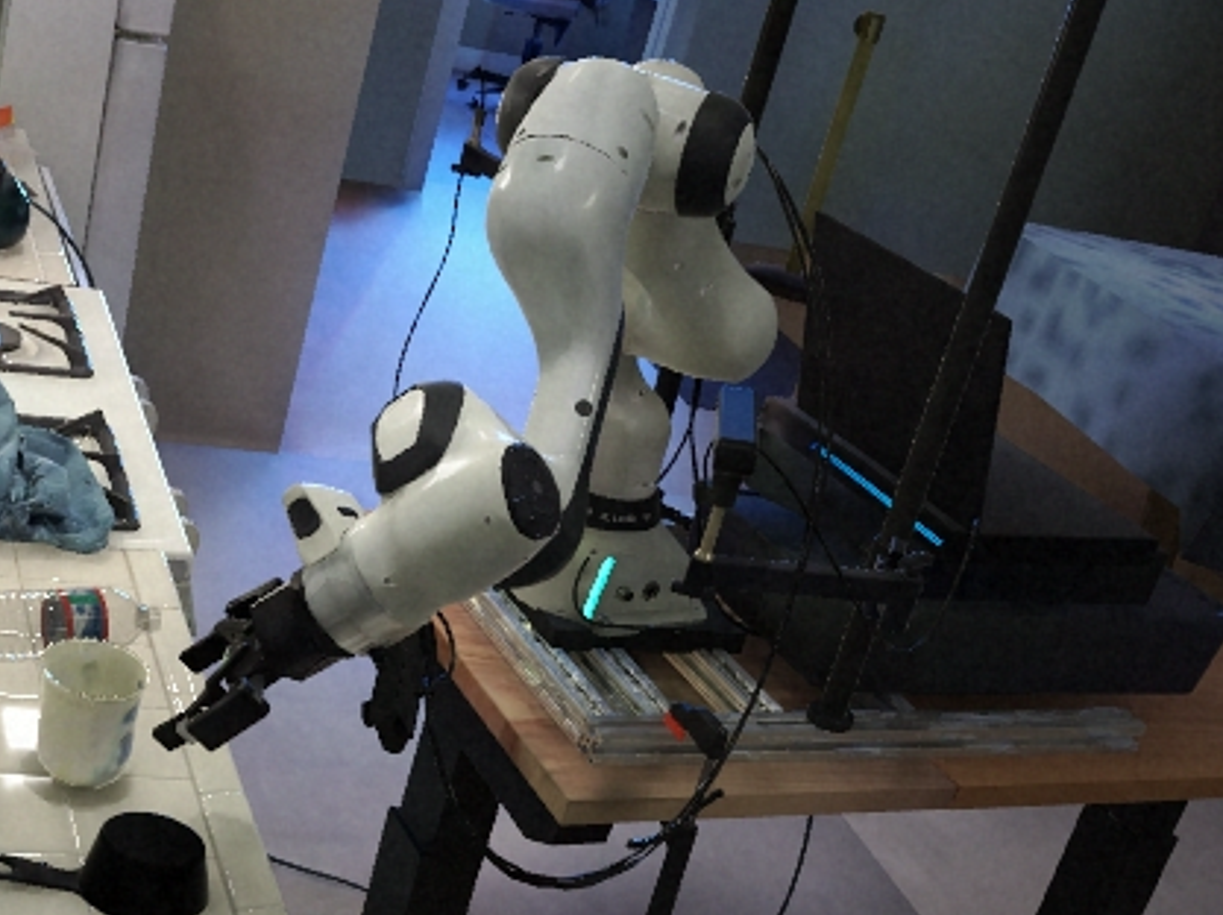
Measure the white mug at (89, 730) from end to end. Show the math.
Real size ≈ 12.5 cm
Edges: (85, 791), (97, 639)
Size in pixels = sqrt((97 - 85)^2 + (791 - 639)^2) = 152 px
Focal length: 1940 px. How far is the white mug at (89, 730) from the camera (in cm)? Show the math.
Distance from the camera = focal length * real size / size in pixels = 1940 * 12.5 / 152 = 159.5 cm
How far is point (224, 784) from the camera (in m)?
1.62
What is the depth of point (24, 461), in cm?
198.8
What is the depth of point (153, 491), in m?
2.11
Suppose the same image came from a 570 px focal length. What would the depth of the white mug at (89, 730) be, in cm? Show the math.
Distance from the camera = focal length * real size / size in pixels = 570 * 12.5 / 152 = 46.9 cm
